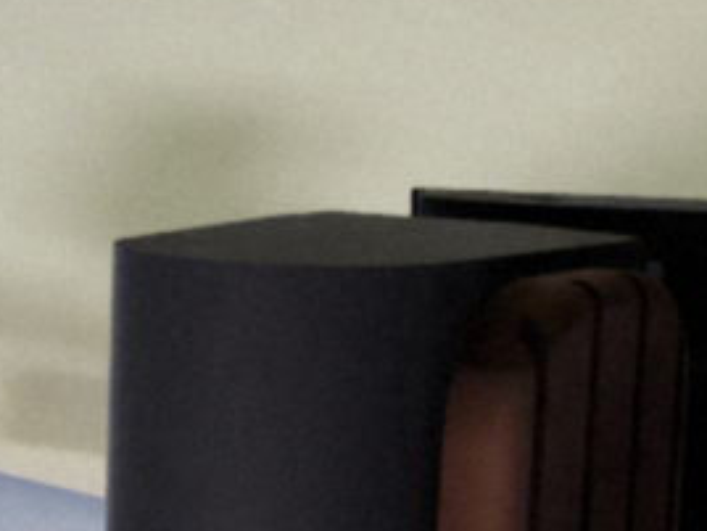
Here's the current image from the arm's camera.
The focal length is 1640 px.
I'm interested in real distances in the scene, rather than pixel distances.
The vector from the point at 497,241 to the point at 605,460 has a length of 0.9cm.
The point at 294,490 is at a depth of 4.8cm.
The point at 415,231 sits 6.4cm from the camera.
